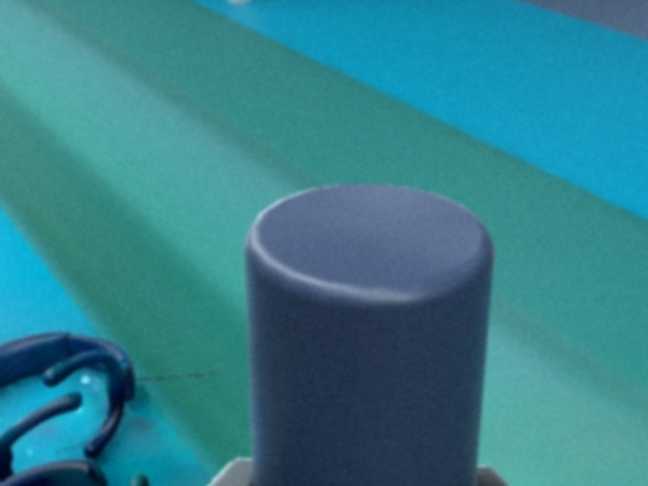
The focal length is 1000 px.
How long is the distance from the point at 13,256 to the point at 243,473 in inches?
38.12

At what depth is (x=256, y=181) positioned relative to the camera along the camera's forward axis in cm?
112.6

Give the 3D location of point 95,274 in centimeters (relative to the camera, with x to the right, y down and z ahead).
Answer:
(-22.2, 3.0, 98.4)

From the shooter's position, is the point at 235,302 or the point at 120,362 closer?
the point at 120,362

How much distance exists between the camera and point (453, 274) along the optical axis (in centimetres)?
8.1

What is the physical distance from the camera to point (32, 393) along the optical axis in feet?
2.716

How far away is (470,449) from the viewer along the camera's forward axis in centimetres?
9.1

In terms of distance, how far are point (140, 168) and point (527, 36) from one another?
24.17 inches

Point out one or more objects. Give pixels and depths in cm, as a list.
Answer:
- dark press handle [388, 298]: 7.9 cm
- dark blue open ring [120, 371]: 75.9 cm

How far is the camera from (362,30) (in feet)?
5.004

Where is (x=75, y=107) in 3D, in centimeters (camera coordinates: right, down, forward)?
(-33.8, -18.5, 136.3)

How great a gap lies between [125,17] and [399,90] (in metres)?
0.609

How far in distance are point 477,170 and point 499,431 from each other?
0.420 metres

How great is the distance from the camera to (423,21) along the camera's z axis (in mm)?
1539

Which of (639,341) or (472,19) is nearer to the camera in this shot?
(639,341)

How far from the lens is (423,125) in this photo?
1215mm

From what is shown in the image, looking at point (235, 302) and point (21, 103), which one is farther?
point (21, 103)

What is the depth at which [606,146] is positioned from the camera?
1120mm
